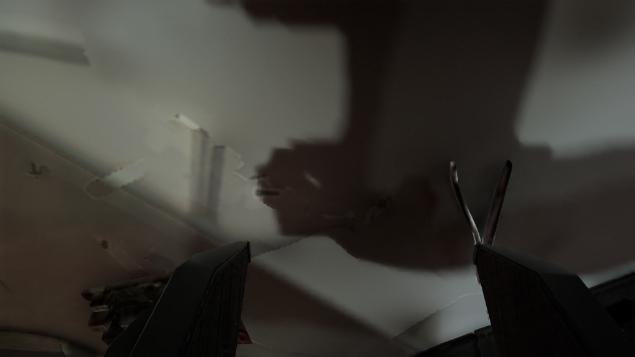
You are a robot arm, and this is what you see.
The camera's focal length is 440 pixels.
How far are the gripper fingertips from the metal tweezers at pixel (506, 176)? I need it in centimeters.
7.1 cm
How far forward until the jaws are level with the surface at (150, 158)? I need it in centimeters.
4.8 cm
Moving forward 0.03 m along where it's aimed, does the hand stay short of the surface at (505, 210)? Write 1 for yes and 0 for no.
1
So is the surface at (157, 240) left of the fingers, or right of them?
left
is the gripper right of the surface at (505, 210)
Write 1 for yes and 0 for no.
0
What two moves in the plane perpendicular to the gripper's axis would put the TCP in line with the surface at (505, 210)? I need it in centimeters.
right by 5.9 cm, down by 2.5 cm
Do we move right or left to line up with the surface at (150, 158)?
left
